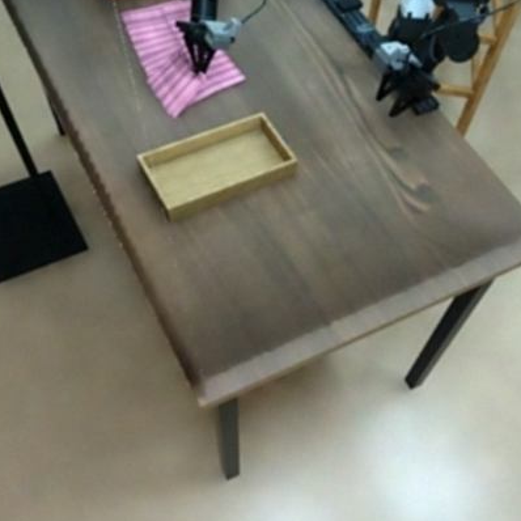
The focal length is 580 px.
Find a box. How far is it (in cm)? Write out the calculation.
Pixel: (181, 179)
Endpoints: (152, 190), (285, 139)
Size in pixels = √((285 - 152)² + (190 - 139)²) = 142 px
Real size ≈ 31.1 cm
Distance from the camera = focal length × real size / size in pixels = 580 × 31.1 / 142 = 127.0 cm
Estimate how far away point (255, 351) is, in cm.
107.5
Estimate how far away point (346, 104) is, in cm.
138.2
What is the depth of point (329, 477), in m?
1.753
